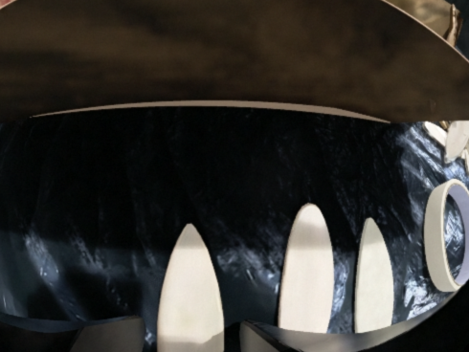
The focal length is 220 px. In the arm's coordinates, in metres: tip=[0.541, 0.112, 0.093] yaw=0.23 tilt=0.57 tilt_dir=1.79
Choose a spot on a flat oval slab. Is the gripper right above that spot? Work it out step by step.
Flat oval slab: pixel (449, 155)
Spot straight below the gripper: (189, 316)
Gap right in the image ≈ 0.245 m
Gap up in the image ≈ 0.086 m
Image right, in the arm's axes = (cos(yaw), sin(yaw)) = (cos(0.23), sin(0.23)) = (0.974, 0.228)
Image up, in the arm's axes = (-sin(yaw), cos(yaw)) = (-0.228, 0.974)
Move = gap right · image right + gap up · image up = 0.245 · (0.974, 0.228) + 0.086 · (-0.228, 0.974) = (0.219, 0.140) m
New position = tip + move = (0.541, 0.112) + (0.219, 0.140) = (0.760, 0.252) m
Distance to move = √(0.219² + 0.140²) = 0.260 m
Lined up (within 0.02 m)? 0.260 ≥ 0.02, so no
